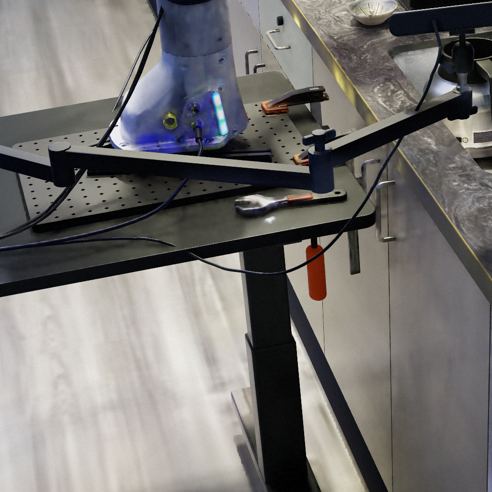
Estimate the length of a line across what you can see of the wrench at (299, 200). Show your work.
Physical size ≈ 16.8 cm
Opposite edges: (234, 206), (346, 197)
Size in the image = √((346 − 234)² + (206 − 197)²) = 112 px
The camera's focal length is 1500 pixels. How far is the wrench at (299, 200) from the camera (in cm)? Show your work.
Distance from the camera = focal length × physical size ÷ size in the image = 1500 × 16.8 ÷ 112 = 225.0 cm
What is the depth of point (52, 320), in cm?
350.9
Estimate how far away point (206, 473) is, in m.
2.947
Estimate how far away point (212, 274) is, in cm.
363.6
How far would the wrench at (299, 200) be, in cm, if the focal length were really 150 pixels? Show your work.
Distance from the camera = focal length × physical size ÷ size in the image = 150 × 16.8 ÷ 112 = 22.5 cm
